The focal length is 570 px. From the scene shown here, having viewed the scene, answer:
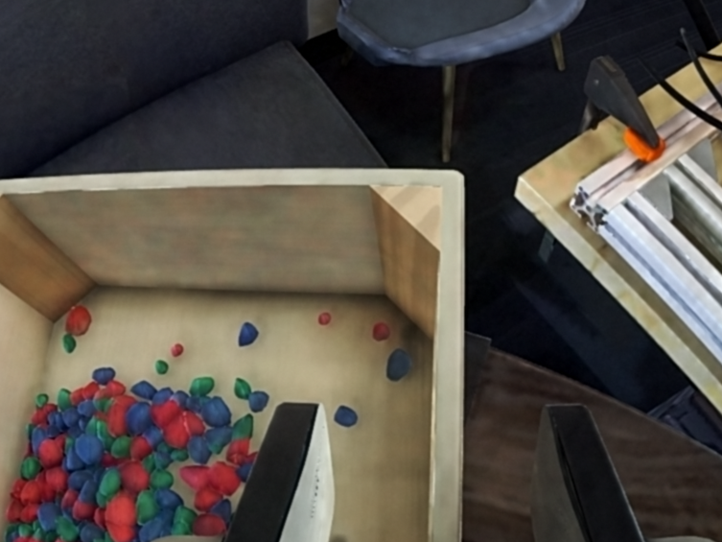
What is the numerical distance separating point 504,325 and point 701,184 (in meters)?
0.82

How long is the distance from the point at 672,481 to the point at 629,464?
0.57 inches

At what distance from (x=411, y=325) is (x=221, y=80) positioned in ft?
3.68

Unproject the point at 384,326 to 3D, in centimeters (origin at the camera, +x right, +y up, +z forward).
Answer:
(0.6, -1.5, 15.4)

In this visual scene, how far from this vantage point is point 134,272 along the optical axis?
0.16 meters

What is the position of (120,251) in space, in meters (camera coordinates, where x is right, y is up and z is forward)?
(-0.068, 0.005, 0.150)

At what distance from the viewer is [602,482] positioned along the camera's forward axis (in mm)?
60

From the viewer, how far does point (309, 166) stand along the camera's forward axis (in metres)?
1.02

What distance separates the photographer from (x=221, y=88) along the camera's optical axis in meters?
1.13

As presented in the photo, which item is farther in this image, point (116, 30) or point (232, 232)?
point (116, 30)

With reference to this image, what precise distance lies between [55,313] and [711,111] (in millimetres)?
572

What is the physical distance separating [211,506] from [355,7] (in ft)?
4.43

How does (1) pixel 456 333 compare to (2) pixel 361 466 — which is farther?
(2) pixel 361 466

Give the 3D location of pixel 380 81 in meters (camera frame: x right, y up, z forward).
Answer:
(0.048, 0.552, 1.590)

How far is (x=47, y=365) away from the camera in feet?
0.54

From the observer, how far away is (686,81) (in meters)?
0.53

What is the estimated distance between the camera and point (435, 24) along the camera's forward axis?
1.21 meters

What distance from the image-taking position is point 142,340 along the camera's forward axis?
164 mm

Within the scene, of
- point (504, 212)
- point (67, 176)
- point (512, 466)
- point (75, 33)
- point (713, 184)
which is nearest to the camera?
point (67, 176)

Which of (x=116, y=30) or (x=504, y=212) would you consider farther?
(x=504, y=212)

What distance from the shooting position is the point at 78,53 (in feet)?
3.07

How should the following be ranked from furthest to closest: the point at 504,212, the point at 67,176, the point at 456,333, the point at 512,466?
the point at 504,212 → the point at 512,466 → the point at 67,176 → the point at 456,333

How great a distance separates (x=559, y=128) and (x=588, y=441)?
154.7 cm
